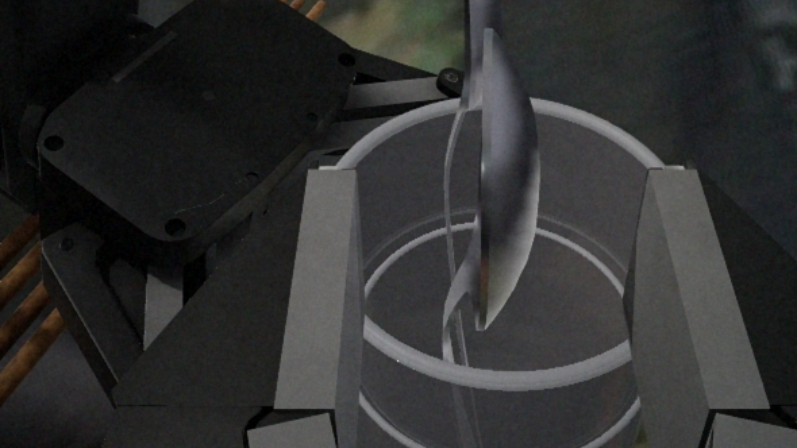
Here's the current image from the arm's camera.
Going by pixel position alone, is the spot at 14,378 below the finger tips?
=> Yes.
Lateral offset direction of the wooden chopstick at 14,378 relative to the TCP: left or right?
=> Pretty sure it's left.
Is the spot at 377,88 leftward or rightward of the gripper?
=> From what I can see, left.
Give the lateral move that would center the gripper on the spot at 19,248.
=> 6.0in left to line up with the spot at 19,248.
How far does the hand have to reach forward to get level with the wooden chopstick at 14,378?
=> Approximately 3.6in.
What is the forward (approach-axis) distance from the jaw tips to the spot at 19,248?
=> That'd be 5.8in.
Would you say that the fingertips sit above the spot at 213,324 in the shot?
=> Yes.
